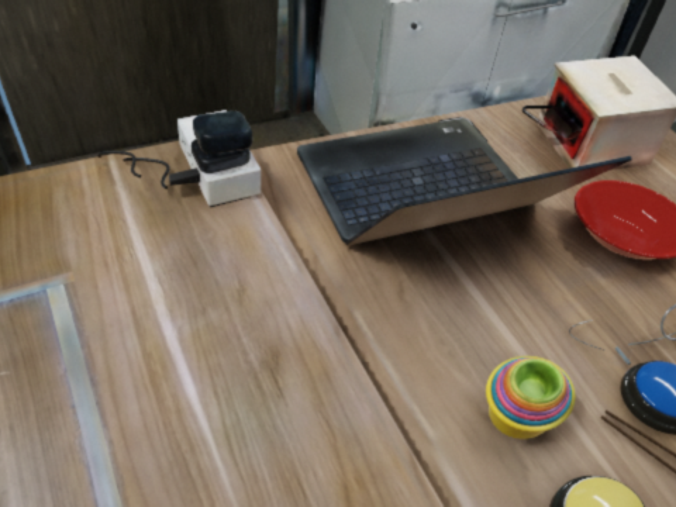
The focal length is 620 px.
The 3D distance between the black laptop at pixel 444,176 and the black gadget at pixel 202,159 comes to 37.7 centimetres.
The camera sees the black laptop at pixel 444,176 at a depth of 95.4 centimetres.
The black gadget at pixel 202,159 is at a depth of 77.3 centimetres.
The z-distance from the camera to the green stacking cup at pixel 530,375 is 67.0 centimetres.
The red bowl at pixel 621,211 sits 92.7 centimetres from the camera.
